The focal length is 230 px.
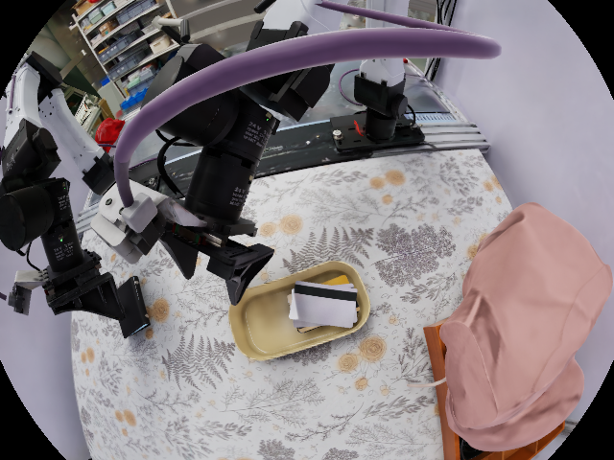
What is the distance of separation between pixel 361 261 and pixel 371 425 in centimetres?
25.9

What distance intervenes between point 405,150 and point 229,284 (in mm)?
422

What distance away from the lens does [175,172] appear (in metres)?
0.48

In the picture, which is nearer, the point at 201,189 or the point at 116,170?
the point at 116,170

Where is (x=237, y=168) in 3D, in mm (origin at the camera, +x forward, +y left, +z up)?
(182, 58, 52)

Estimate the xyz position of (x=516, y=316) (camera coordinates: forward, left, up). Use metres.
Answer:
(0.111, -0.155, -0.064)

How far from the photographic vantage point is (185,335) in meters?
0.32

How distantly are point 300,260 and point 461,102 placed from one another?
2.053 feet

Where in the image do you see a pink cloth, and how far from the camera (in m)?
(519,296), 0.118 m

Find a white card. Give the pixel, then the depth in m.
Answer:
(338, 313), 0.287 m

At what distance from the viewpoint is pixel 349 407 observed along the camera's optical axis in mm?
256

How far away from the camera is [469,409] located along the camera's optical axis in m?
0.11

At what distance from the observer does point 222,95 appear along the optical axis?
140 millimetres

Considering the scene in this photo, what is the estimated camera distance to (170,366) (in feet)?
0.98

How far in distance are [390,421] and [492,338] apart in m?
0.24

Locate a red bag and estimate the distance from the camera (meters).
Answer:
(108, 126), 0.597 meters

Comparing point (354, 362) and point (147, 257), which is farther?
point (147, 257)

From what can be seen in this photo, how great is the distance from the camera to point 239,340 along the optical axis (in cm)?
28.4

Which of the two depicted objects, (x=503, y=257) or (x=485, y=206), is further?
(x=485, y=206)

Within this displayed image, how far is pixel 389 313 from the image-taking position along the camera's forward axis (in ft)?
1.01
